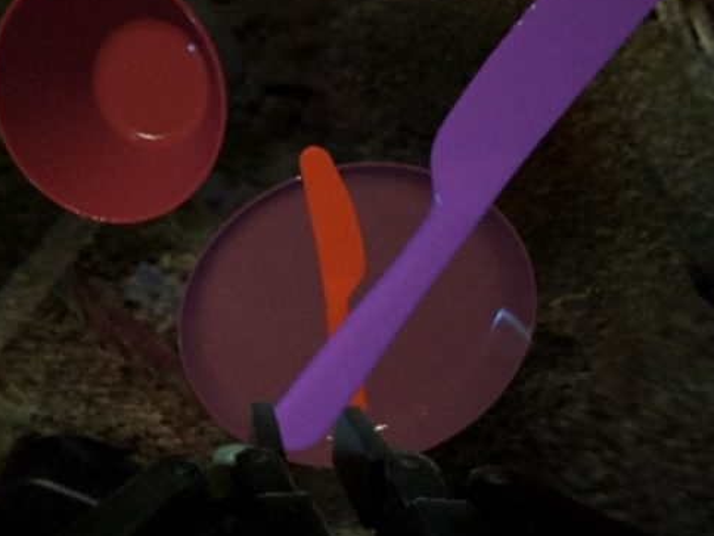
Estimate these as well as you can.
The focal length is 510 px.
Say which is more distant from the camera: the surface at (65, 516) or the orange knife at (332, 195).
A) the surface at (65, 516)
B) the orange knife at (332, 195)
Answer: A)
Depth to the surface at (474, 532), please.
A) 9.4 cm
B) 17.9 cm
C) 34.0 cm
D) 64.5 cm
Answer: A)
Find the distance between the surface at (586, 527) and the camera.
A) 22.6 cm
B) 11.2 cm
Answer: B)
